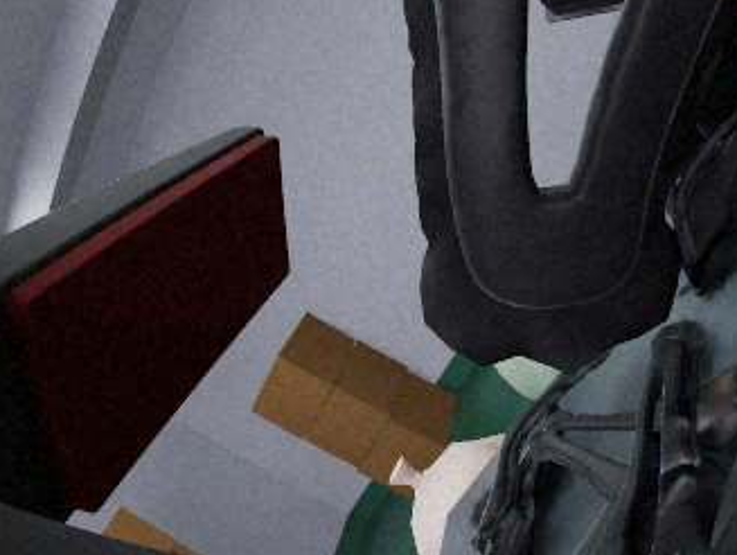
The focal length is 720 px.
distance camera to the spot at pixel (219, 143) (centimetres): 9.4
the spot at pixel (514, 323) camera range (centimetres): 12.9
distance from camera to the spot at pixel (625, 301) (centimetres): 12.6
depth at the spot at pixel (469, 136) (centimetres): 10.4
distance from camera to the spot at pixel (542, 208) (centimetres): 10.6
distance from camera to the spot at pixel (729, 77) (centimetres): 53.9
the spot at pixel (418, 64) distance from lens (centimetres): 11.1
